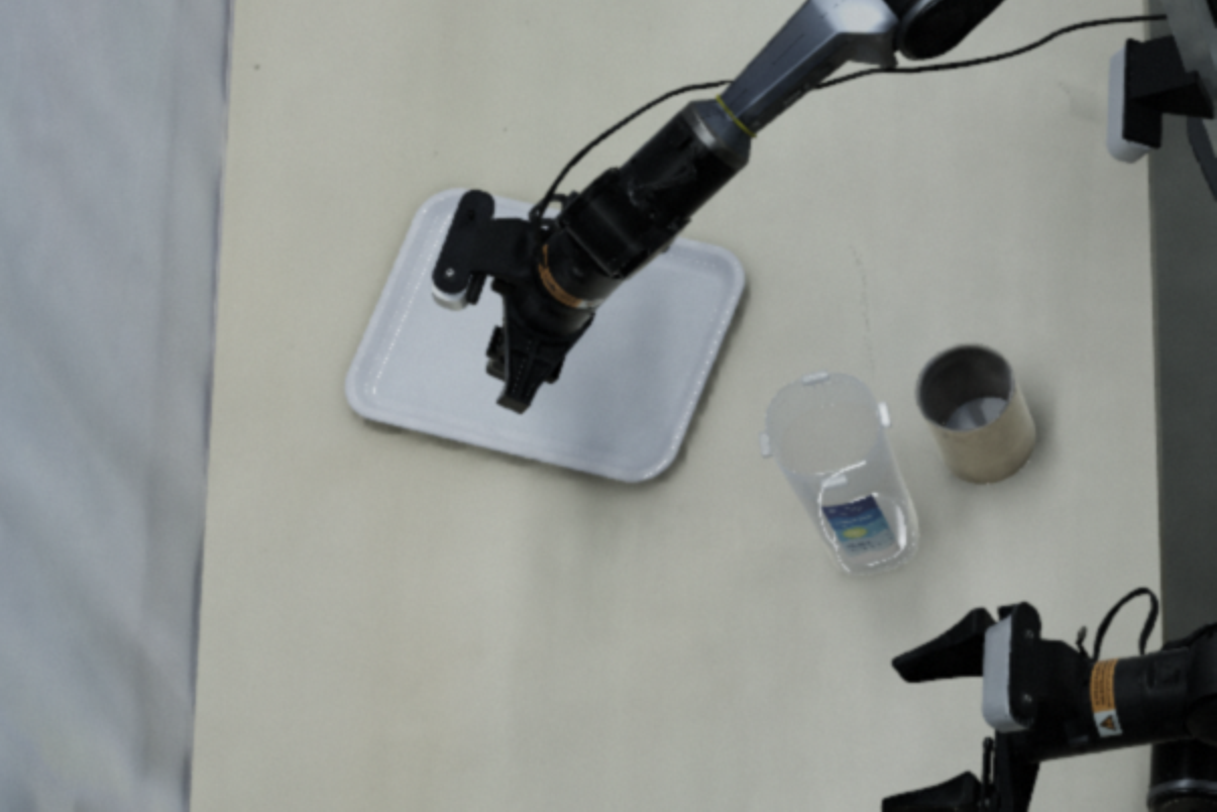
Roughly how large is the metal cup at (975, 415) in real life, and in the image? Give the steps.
True size ≈ 10.3 cm
Endpoints: (948, 347), (1001, 480)
Size in pixels = √((1001 − 948)² + (480 − 347)²) = 143 px
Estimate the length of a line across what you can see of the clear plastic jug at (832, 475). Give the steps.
True size ≈ 7.5 cm
Endpoints: (790, 486), (895, 459)
Size in pixels = √((895 − 790)² + (486 − 459)²) = 108 px
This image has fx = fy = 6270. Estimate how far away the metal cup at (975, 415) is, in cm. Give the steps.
Distance = focal length × true size ÷ size in pixels = 6270 × 10.3 ÷ 143 = 451.6 cm
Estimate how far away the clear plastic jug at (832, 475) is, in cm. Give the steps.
Distance = focal length × true size ÷ size in pixels = 6270 × 7.5 ÷ 108 = 435.4 cm
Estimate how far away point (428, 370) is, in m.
4.531
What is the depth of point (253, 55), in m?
4.709
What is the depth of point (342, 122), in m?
4.659
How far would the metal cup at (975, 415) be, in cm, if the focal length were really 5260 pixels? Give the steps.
Distance = focal length × true size ÷ size in pixels = 5260 × 10.3 ÷ 143 = 378.9 cm
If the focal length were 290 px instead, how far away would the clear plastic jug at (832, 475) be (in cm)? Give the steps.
Distance = focal length × true size ÷ size in pixels = 290 × 7.5 ÷ 108 = 20.1 cm
